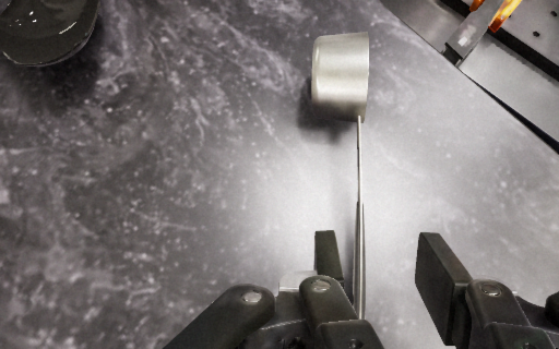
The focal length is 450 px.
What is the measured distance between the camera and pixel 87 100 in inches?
9.28

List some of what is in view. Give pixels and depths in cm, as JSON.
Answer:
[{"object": "measuring scoop", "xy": [344, 60], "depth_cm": 19.7}]

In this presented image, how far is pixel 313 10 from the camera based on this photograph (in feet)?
0.839

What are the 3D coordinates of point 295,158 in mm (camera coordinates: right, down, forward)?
(8, -8, 225)

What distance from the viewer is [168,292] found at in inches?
8.00

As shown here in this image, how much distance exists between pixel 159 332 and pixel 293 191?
8.8 centimetres

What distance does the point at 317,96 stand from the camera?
20.3 centimetres

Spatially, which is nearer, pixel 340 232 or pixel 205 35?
pixel 340 232

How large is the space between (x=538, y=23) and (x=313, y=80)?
243 millimetres

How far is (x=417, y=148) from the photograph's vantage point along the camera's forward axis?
0.227m

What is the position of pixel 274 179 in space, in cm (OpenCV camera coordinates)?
(-0.2, 0.2, 22.2)

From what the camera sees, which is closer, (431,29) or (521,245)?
(521,245)

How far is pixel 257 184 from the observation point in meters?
0.221

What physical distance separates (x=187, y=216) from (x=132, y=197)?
0.094ft

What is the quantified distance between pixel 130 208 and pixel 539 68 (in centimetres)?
31.5

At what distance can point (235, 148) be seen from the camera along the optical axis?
0.227 m

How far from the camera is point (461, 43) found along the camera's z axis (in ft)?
0.973
